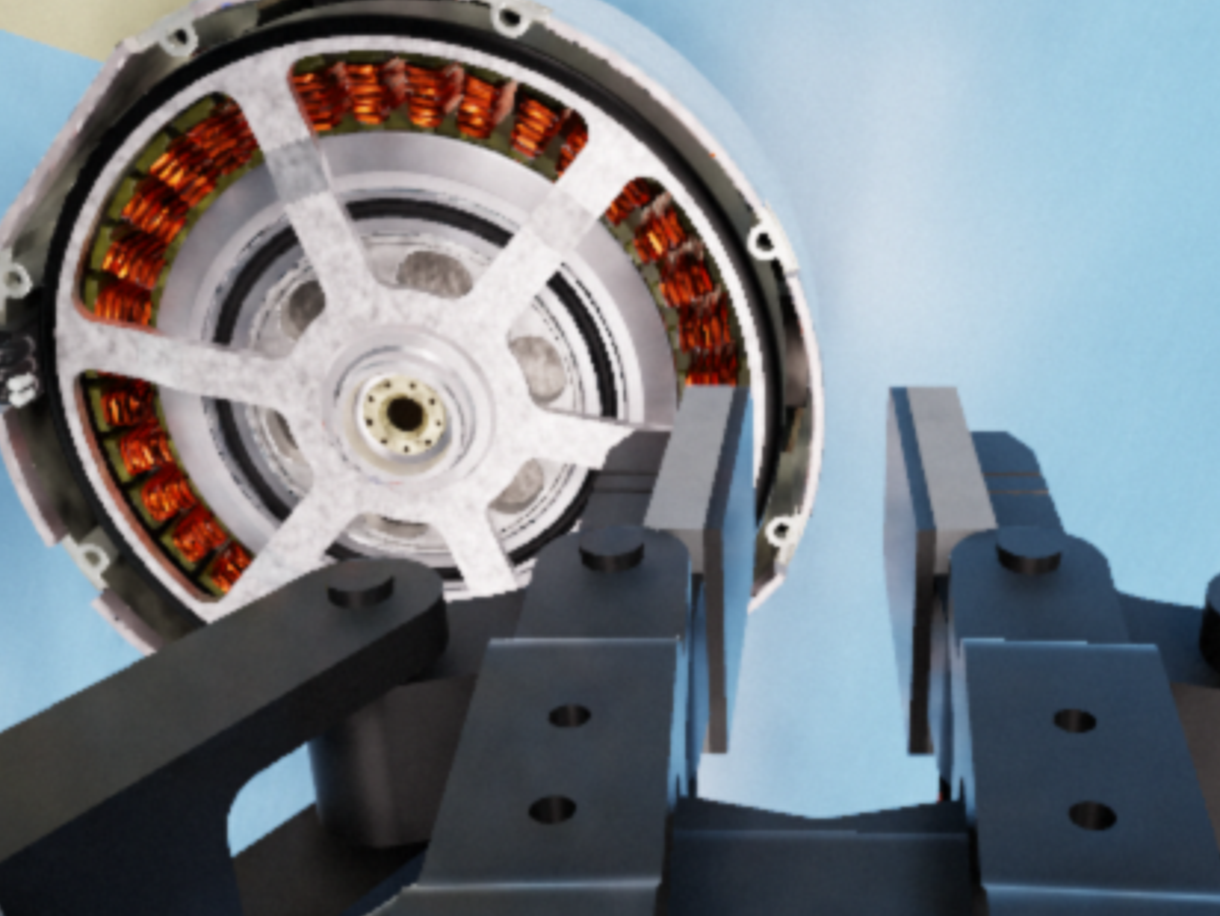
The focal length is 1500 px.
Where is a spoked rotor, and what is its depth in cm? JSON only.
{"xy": [453, 397], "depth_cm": 16.9}
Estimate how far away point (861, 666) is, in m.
0.225
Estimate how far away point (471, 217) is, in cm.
16.7
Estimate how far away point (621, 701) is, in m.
0.089
